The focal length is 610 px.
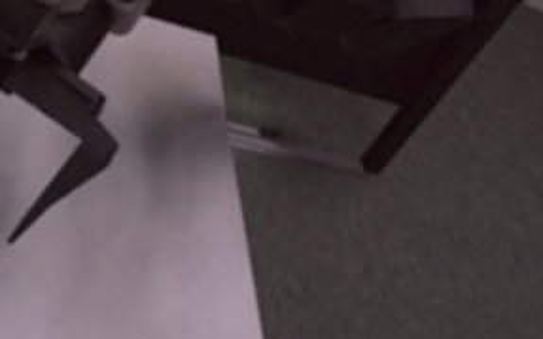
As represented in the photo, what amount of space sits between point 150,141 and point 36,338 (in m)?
0.243

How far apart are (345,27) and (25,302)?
0.342 metres

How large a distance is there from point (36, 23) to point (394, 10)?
0.344 meters

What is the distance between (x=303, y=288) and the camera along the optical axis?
156.2cm

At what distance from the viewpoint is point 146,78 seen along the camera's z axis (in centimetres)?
65.2

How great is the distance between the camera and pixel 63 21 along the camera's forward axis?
0.337 m

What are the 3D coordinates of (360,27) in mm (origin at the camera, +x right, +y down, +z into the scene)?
(74, -120, 540)

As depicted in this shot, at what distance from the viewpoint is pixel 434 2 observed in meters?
0.534

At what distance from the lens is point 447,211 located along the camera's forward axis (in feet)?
6.994

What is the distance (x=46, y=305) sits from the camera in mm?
409

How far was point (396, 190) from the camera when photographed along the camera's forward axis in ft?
6.832

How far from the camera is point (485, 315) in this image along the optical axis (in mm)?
1821

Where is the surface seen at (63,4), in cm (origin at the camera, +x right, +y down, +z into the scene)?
(-11.5, -9.0, 33.0)

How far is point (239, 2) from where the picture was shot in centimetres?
47.9

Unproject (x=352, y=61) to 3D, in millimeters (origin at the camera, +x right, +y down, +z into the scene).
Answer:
(229, -308, 1818)
